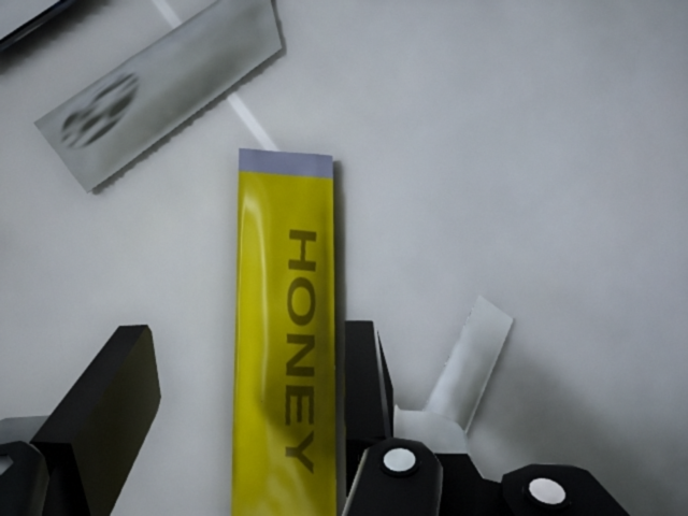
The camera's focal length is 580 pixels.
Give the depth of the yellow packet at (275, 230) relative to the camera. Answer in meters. The yellow packet at (275, 230) sits about 0.157 m away.
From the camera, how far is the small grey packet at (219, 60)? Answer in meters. About 0.162 m.
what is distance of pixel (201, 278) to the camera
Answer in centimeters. 16.3 cm.
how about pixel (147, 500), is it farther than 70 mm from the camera Yes
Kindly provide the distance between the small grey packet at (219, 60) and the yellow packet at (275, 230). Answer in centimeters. Estimated: 5.1 cm.
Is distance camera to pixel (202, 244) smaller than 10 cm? No
